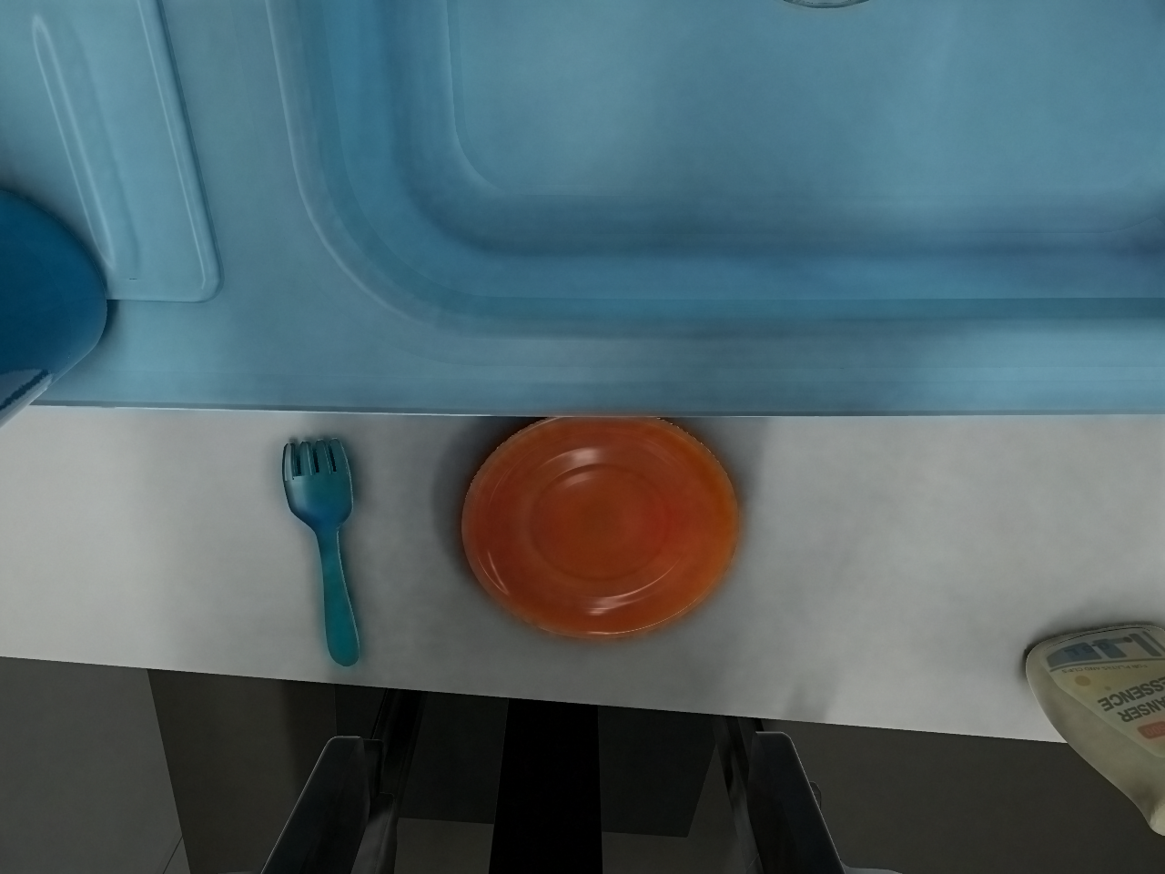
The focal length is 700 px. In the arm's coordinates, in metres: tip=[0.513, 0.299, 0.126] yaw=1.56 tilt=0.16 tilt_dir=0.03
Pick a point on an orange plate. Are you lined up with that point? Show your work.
Orange plate: pixel (611, 542)
Going straight down, the gripper lands at: (567, 464)
Gap right in the image ≈ 0.016 m
Gap up in the image ≈ -0.033 m
Image right, in the arm's axes = (cos(yaw), sin(yaw)) = (cos(1.56), sin(1.56)) = (0.011, 1.000)
Image up, in the arm's axes = (-sin(yaw), cos(yaw)) = (-1.000, 0.011)
Move = gap right × image right + gap up × image up = 0.016 × (0.011, 1.000) + (-0.033) × (-1.000, 0.011) = (0.033, 0.016) m
Goal = tip + move = (0.513, 0.299) + (0.033, 0.016) = (0.546, 0.315) m
Distance to move = √(0.033² + 0.016²) = 0.037 m
Lined up (within 0.02 m)? 0.037 ≥ 0.02, so no
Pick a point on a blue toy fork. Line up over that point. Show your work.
Blue toy fork: pixel (328, 498)
Going straight down, the gripper lands at: (567, 464)
Gap right in the image ≈ -0.085 m
Gap up in the image ≈ -0.011 m
Image right, in the arm's axes = (cos(yaw), sin(yaw)) = (cos(1.56), sin(1.56)) = (0.011, 1.000)
Image up, in the arm's axes = (-sin(yaw), cos(yaw)) = (-1.000, 0.011)
Move = gap right × image right + gap up × image up = -0.085 × (0.011, 1.000) + (-0.011) × (-1.000, 0.011) = (0.010, -0.085) m
Goal = tip + move = (0.513, 0.299) + (0.010, -0.085) = (0.523, 0.214) m
Distance to move = √(0.010² + (-0.085)²) = 0.086 m
Already lined up (within 0.02 m)? 0.086 ≥ 0.02, so no
